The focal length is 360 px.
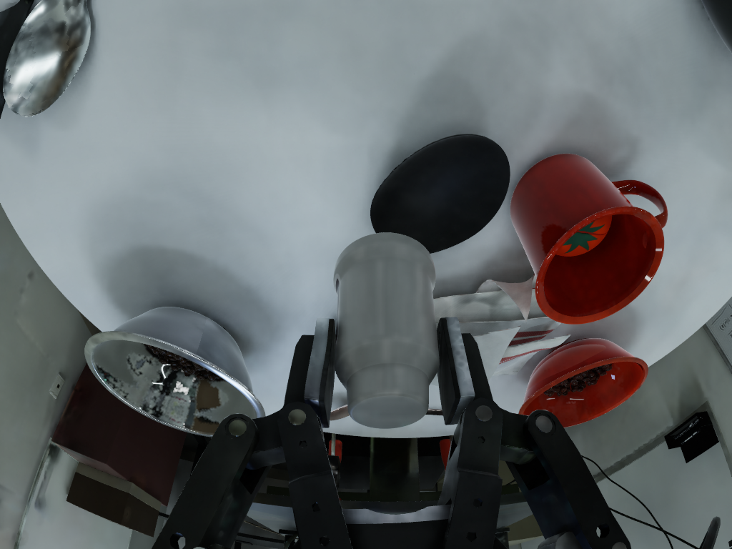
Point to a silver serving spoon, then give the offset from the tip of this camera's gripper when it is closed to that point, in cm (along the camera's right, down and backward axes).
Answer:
(56, 41), offset (-22.9, -18.7, -0.9)

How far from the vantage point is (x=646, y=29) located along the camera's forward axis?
14.7cm

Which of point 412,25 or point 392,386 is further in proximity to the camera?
point 412,25

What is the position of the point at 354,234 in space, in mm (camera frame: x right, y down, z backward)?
(-8, -30, -271)

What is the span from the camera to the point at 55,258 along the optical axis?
29.5 cm

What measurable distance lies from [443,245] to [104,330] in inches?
16.44

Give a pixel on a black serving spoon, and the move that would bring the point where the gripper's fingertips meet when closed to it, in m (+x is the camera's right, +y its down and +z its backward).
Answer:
(476, 175), offset (0.061, -0.082, -0.069)

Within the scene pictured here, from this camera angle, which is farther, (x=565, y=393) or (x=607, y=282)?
(x=565, y=393)

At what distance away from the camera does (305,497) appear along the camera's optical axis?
0.078 meters

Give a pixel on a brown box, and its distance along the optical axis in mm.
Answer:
(89, 497), 1138 mm

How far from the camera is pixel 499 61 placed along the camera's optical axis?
0.181m

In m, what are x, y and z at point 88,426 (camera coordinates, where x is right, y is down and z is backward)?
(-1.248, 0.685, -1.194)

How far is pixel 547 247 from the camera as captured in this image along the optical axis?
18.6 centimetres

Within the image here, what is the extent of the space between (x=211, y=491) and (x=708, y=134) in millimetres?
380

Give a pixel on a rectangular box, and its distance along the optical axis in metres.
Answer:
(140, 495), 1.339 metres

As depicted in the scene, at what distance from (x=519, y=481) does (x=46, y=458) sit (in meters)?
1.917

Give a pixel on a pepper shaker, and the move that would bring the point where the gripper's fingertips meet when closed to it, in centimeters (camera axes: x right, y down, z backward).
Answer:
[381,311], offset (-0.3, -0.9, 2.2)

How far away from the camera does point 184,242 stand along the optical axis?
0.280 m

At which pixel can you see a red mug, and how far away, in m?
(564,206), 0.183 m

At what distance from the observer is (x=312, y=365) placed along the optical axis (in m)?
0.116

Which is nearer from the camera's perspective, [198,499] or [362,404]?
[198,499]

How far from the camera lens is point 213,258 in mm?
291

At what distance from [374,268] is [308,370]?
0.046 m
